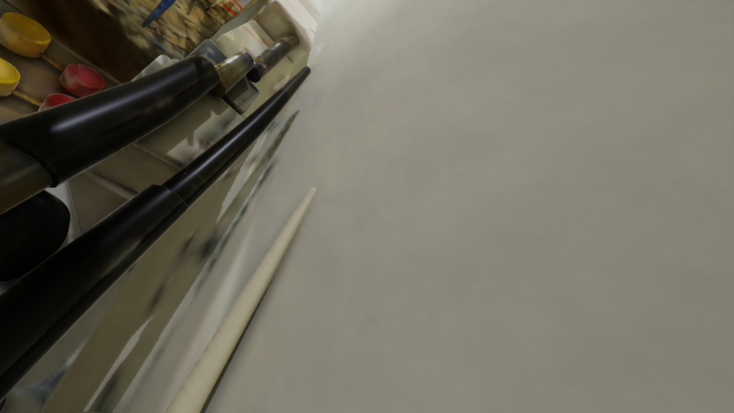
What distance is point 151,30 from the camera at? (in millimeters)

198

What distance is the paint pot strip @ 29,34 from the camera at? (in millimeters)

152

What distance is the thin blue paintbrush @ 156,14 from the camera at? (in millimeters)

180

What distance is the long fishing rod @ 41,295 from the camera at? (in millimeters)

94

